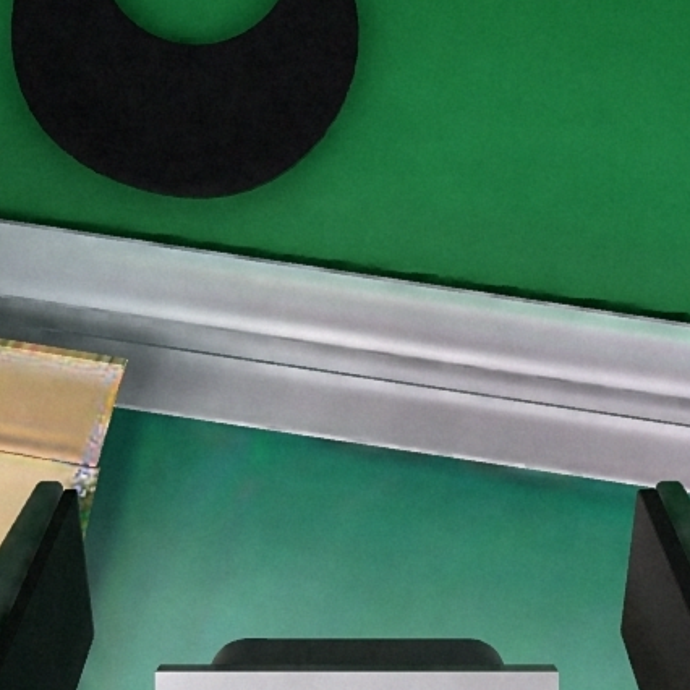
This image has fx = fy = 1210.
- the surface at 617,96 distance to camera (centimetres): 30.1
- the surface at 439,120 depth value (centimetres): 30.1
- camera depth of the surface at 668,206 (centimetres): 30.0
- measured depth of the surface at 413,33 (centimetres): 30.2
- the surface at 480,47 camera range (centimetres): 30.2
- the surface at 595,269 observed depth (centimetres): 30.0
